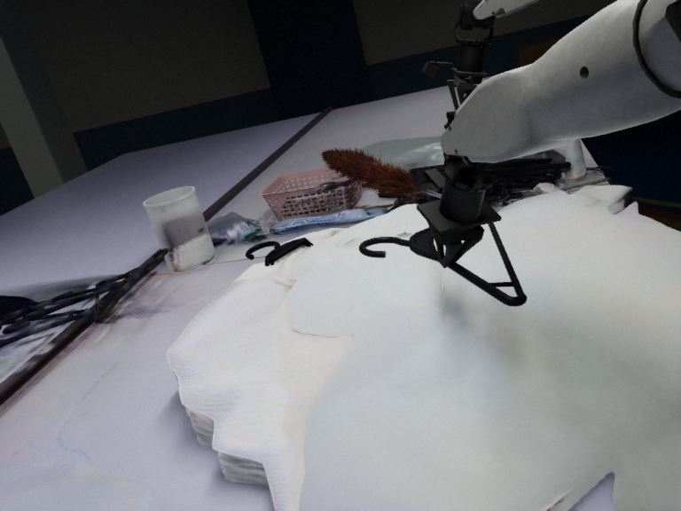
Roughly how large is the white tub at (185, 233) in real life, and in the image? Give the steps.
Actual size ≈ 25.5 cm
Edge pixels: (167, 190), (193, 269)
Size in the image = √((193 - 167)² + (269 - 190)²) = 83 px
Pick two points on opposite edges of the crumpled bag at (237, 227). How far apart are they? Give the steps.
Actual size ≈ 9.4 cm
Edge pixels: (235, 212), (240, 243)
Size in the image = √((240 - 235)² + (243 - 212)²) = 31 px
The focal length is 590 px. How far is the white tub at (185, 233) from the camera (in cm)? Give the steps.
Distance = focal length × actual size / size in the image = 590 × 25.5 / 83 = 181.3 cm
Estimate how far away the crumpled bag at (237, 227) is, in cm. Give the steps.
Distance = focal length × actual size / size in the image = 590 × 9.4 / 31 = 178.9 cm
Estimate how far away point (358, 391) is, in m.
0.822
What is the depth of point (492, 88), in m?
0.634
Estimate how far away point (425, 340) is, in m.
0.849
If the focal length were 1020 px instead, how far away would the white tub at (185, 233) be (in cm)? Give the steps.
Distance = focal length × actual size / size in the image = 1020 × 25.5 / 83 = 313.4 cm
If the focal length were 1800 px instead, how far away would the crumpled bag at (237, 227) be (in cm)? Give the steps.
Distance = focal length × actual size / size in the image = 1800 × 9.4 / 31 = 545.8 cm
